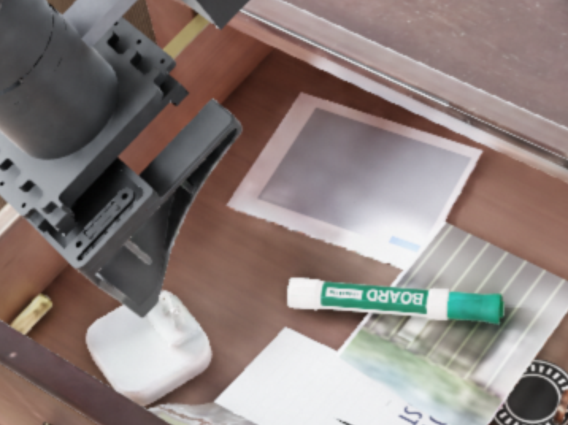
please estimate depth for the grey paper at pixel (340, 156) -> It's 100.0 centimeters away.
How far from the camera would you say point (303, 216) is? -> The camera is 97.5 centimeters from point (303, 216).
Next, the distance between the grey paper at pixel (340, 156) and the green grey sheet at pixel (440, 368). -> ~17.2 centimeters
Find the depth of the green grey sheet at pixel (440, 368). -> 89.2 centimeters or so.
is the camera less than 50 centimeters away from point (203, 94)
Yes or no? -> no
